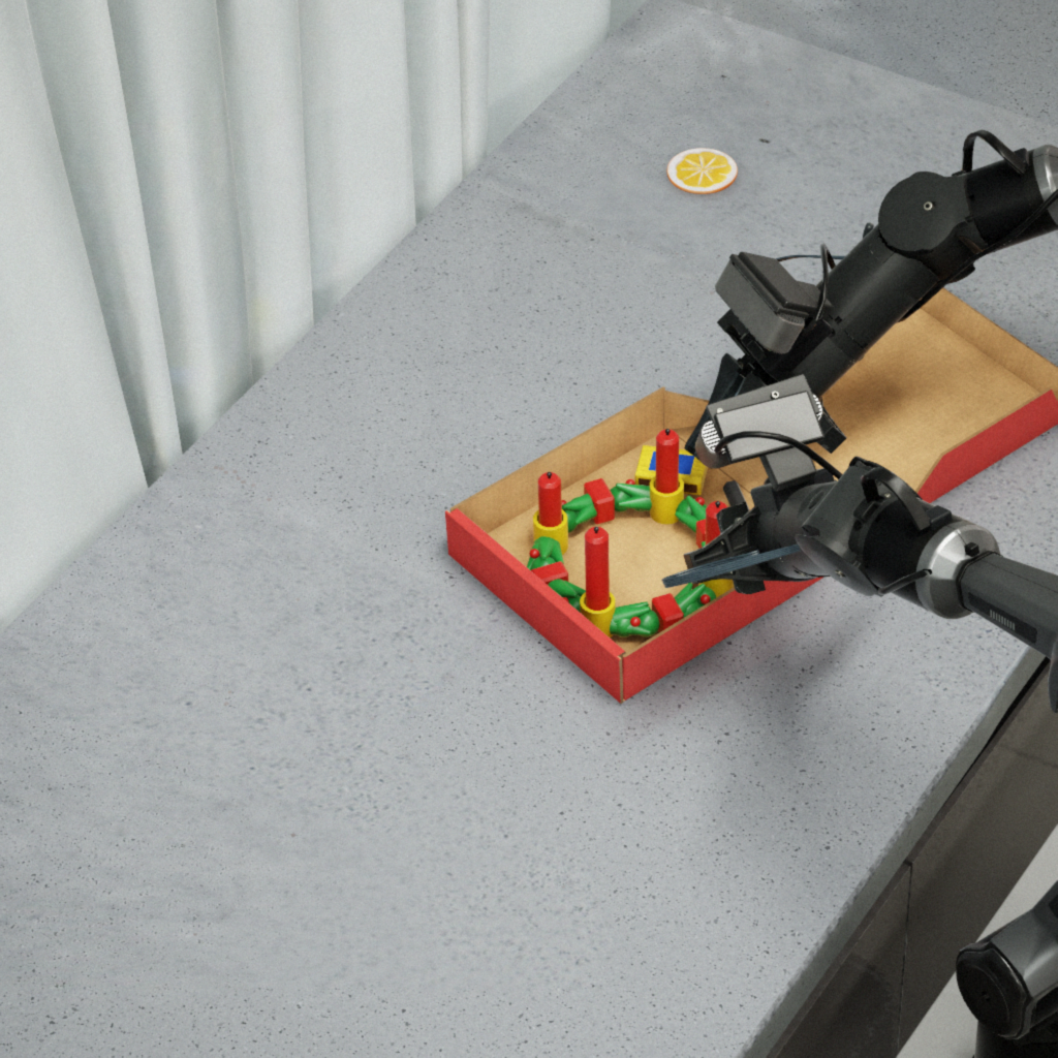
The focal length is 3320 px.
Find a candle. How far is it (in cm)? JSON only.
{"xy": [667, 478], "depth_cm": 231.2}
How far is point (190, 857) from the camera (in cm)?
213.3
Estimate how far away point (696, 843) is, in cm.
212.9
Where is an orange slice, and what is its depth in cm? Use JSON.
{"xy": [702, 165], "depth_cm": 262.9}
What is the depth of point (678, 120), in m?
2.68
